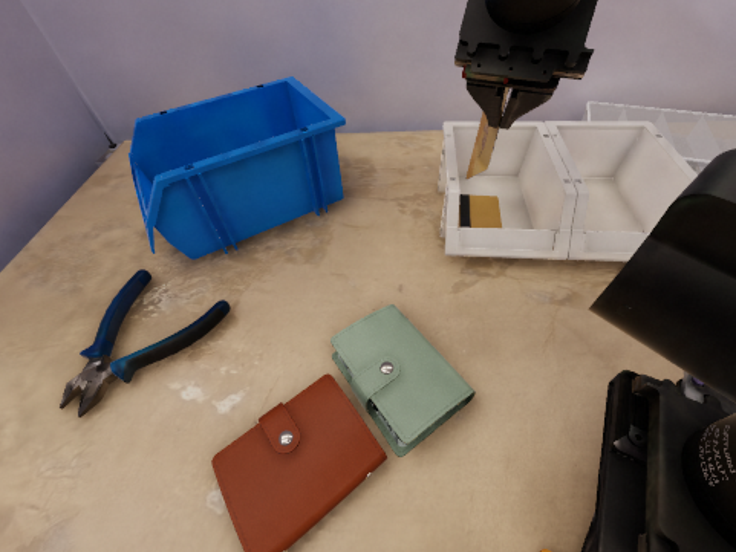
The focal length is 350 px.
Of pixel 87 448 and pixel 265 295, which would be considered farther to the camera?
pixel 265 295

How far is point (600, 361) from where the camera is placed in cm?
30.4

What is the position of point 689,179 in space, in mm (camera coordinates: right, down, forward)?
(313, -95, 334)

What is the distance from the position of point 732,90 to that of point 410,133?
494mm

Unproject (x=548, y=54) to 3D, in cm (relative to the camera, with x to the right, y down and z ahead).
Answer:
(11.1, -13.7, 21.0)

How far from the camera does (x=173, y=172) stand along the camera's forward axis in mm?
327

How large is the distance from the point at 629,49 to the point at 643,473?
0.574 metres

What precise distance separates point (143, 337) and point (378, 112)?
0.467m

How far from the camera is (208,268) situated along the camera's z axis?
0.400m

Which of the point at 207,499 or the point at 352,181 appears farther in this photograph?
the point at 352,181

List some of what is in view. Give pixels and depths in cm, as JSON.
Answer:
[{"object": "green card holder", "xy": [371, 366], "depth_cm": 28.0}, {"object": "blue handled pliers", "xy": [94, 373], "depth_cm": 30.8}, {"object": "blue plastic bin", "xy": [250, 164], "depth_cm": 36.4}, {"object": "brown card holder", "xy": [320, 428], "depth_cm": 26.2}]

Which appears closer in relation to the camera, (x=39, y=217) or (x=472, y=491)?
(x=472, y=491)

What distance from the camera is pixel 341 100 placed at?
556mm

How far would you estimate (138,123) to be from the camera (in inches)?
15.76

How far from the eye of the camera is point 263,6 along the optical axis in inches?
18.26

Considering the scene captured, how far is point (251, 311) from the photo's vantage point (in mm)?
358

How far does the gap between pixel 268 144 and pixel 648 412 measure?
36.7cm

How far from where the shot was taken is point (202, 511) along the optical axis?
250mm
